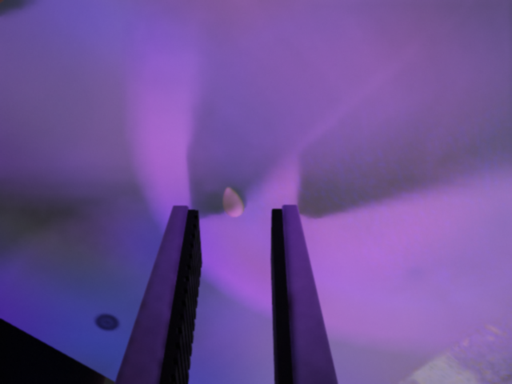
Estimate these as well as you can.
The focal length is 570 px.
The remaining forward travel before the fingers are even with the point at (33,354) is 16 cm.
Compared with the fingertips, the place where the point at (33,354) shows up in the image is lower.
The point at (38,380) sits 33 cm from the gripper's fingertips.
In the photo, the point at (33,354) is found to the left of the gripper.
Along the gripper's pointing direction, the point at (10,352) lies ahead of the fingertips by 15 cm.
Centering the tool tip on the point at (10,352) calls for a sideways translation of 18 cm left.
